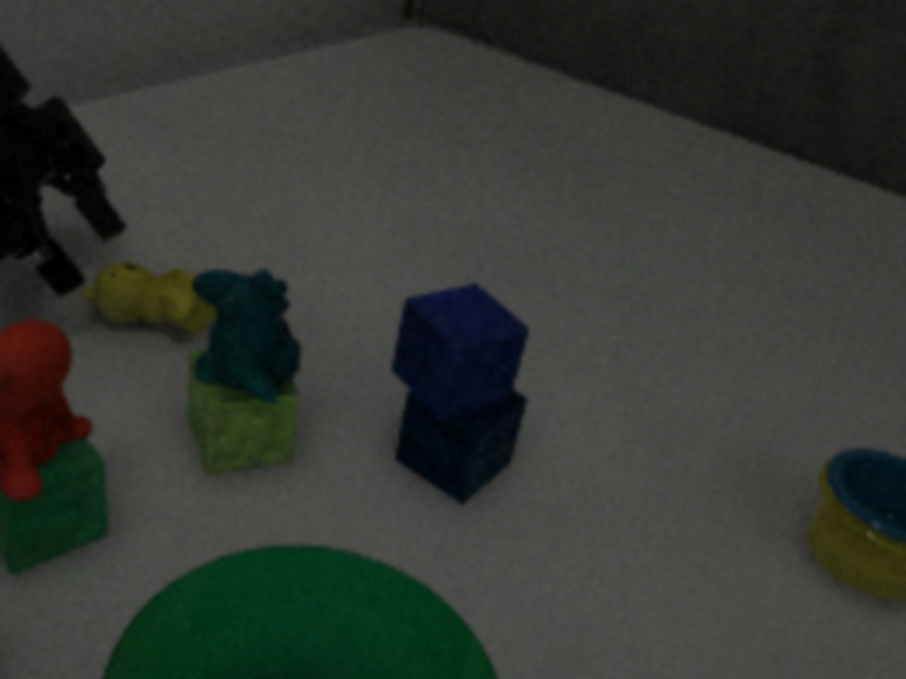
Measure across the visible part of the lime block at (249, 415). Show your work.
True size ≈ 6.5 cm
Edge pixels: (189, 412), (296, 418)
Size in the image = sqrt((296 - 189)^2 + (418 - 412)^2) = 107 px
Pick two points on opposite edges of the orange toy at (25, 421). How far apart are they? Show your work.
True size ≈ 8.2 cm
Edge pixels: (0, 489), (60, 329)
Size in the image = sqrt((60 - 0)^2 + (489 - 329)^2) = 171 px
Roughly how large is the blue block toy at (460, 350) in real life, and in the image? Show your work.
True size ≈ 8.6 cm
Edge pixels: (391, 365), (528, 337)
Size in the image = sqrt((528 - 391)^2 + (365 - 337)^2) = 140 px
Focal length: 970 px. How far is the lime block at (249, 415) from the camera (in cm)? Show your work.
Distance from the camera = focal length * true size / size in the image = 970 * 6.5 / 107 = 58.9 cm
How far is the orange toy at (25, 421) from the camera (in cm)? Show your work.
Distance from the camera = focal length * true size / size in the image = 970 * 8.2 / 171 = 46.5 cm
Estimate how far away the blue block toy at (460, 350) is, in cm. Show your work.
Distance from the camera = focal length * true size / size in the image = 970 * 8.6 / 140 = 59.6 cm
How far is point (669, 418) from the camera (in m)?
0.69
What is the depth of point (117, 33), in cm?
102.6
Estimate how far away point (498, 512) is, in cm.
58.6
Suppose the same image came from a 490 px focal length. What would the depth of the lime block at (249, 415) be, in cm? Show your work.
Distance from the camera = focal length * true size / size in the image = 490 * 6.5 / 107 = 29.8 cm
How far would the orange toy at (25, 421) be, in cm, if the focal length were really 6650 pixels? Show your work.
Distance from the camera = focal length * true size / size in the image = 6650 * 8.2 / 171 = 318.9 cm
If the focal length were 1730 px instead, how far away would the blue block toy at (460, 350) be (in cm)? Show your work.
Distance from the camera = focal length * true size / size in the image = 1730 * 8.6 / 140 = 106.3 cm
